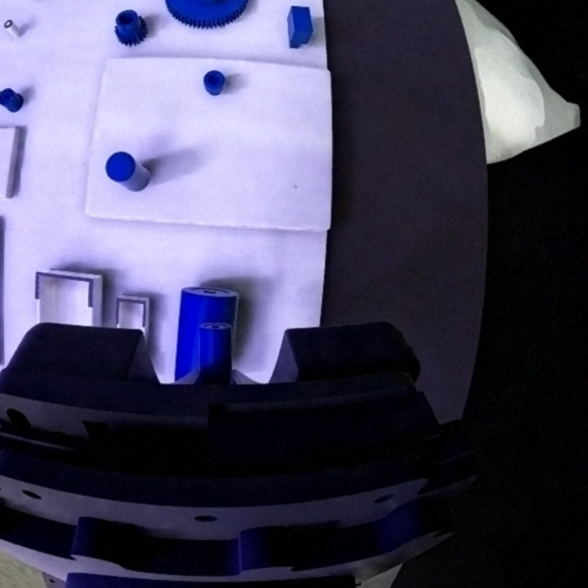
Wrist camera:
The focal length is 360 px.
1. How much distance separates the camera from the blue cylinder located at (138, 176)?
approximately 16.3 centimeters
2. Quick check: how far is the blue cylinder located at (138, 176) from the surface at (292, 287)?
approximately 11.6 centimeters
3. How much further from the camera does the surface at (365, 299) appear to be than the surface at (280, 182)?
approximately 4.5 centimeters
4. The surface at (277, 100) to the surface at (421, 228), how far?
approximately 13.7 centimeters
